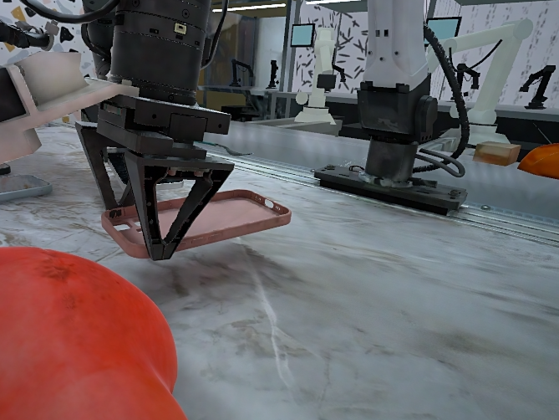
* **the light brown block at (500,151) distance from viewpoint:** 87.8 cm.
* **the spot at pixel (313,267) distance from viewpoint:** 33.7 cm.
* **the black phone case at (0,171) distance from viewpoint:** 49.6 cm.
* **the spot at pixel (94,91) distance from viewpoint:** 19.9 cm.
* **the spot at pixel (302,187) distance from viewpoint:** 58.0 cm.
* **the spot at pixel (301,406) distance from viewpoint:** 19.1 cm.
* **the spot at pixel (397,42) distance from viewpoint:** 45.3 cm.
